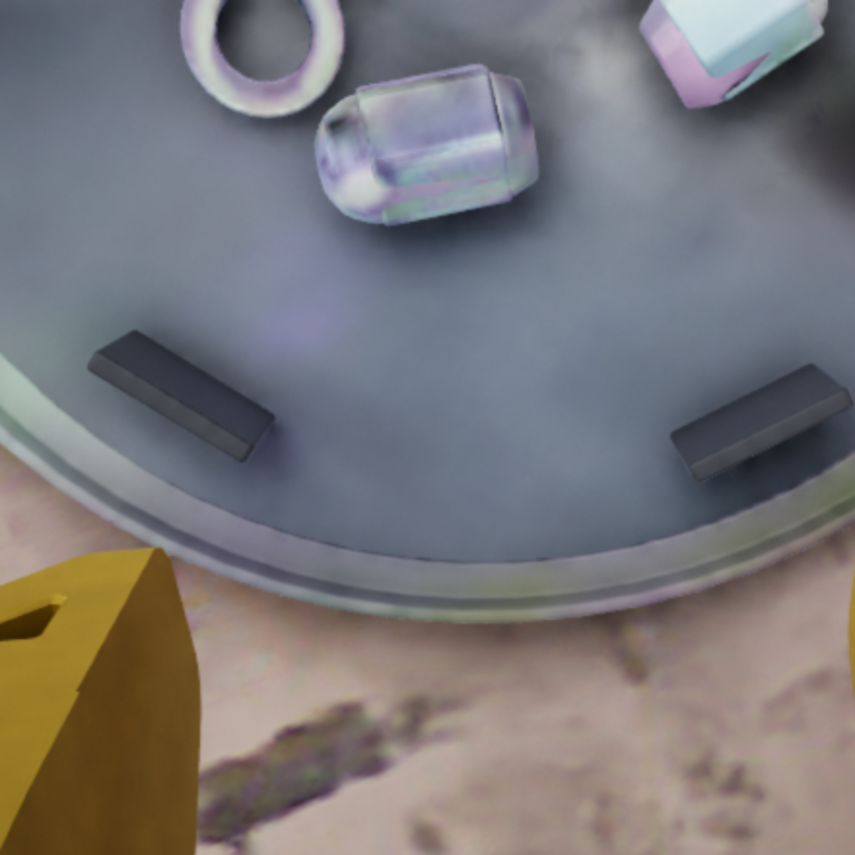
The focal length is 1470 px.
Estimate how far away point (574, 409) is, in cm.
22.2
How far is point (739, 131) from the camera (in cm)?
21.9
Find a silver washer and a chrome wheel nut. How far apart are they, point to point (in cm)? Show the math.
Silver washer: pixel (245, 92), depth ≈ 20.9 cm
Chrome wheel nut: pixel (381, 148), depth ≈ 19.6 cm
Difference in the image plane ≈ 2.4 cm
Depth difference = 20.9 − 19.6 = 1.3 cm
Total distance = √(difference in the image plane² + depth difference²) = √(2.4² + 1.3²) = 2.7 cm
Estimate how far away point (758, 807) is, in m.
0.250
